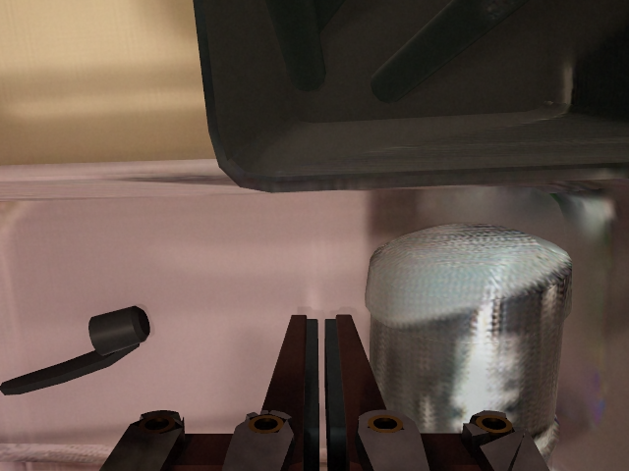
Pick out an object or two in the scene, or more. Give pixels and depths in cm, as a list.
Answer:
- black cap [107,337]: 18.0 cm

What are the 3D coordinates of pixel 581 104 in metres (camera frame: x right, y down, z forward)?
(0.063, -0.031, 0.152)

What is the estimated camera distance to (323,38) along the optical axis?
173 mm

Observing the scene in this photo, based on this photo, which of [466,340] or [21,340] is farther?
[21,340]

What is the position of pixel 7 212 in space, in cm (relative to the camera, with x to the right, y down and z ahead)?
(-8.8, -0.7, 18.4)

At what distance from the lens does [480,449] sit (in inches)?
4.02

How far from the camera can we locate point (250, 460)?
0.10m

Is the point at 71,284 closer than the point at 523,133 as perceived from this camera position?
No

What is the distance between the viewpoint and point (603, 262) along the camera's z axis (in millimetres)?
167

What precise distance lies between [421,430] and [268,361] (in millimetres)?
53

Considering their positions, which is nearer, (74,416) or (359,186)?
(359,186)

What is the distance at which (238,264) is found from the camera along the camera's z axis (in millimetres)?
187

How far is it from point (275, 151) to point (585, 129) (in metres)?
0.06

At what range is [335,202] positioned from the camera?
0.600 feet

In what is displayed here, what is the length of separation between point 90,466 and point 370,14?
15.1 cm

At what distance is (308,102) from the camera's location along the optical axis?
17.6 cm

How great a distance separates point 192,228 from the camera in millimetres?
185
